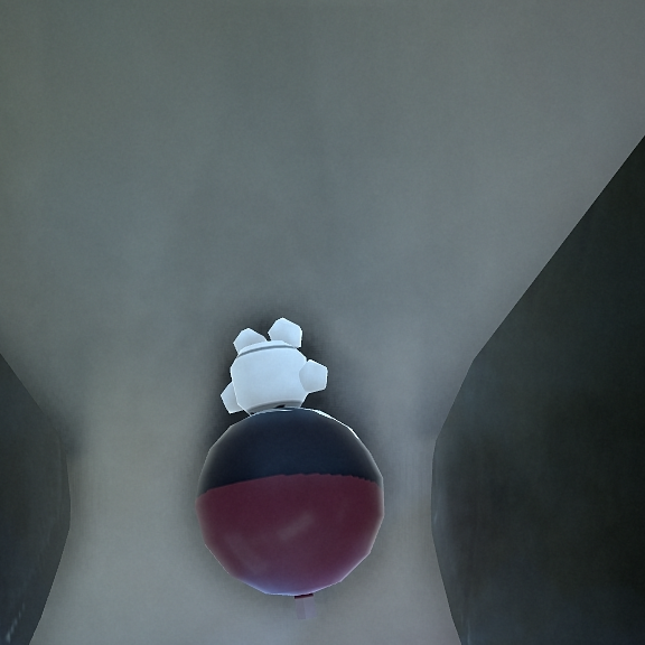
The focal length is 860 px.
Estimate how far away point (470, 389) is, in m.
0.07
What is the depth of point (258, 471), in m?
0.09
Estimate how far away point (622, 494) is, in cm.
4.4
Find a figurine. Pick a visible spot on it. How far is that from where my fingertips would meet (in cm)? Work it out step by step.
Where the fingertips would meet: at (241, 418), depth: about 9.1 cm
Figurine: at (278, 505), depth: about 8.6 cm
Ahead = object depth - fingertip depth = 8.6 - 9.1 = -0.5 cm
Right of the fingertips: about 0.4 cm
Down from the fingertips: about 0.8 cm
Total distance = sqrt(ahead^2 + right^2 + down^2) = sqrt((-0.5)^2 + 0.4^2 + 0.8^2) = 1.0 cm
